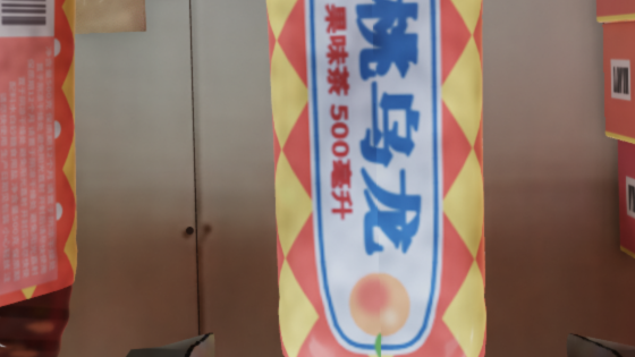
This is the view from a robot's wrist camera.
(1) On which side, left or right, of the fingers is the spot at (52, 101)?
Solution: From what I can see, left.
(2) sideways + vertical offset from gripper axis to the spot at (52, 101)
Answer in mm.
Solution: Move the gripper 107 mm to the left and 54 mm up.
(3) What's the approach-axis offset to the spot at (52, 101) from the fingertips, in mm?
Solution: It's 80 mm.
